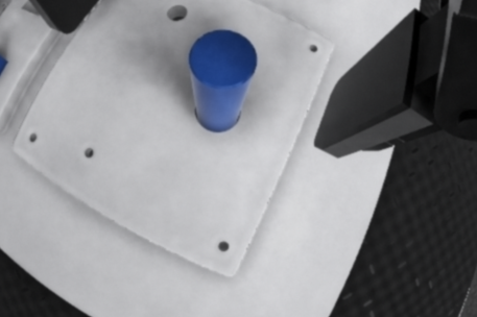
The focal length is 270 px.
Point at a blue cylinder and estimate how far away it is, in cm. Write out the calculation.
Position in the image: (220, 104)
Opposite edges: (192, 81), (250, 81)
Span in pixels = 250 - 192 = 58 px
Actual span ≈ 1.4 cm
Distance = focal length × actual span / span in pixels = 270 × 1.4 / 58 = 6.5 cm
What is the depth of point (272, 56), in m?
0.108
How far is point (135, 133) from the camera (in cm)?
9.2
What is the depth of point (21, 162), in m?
0.087
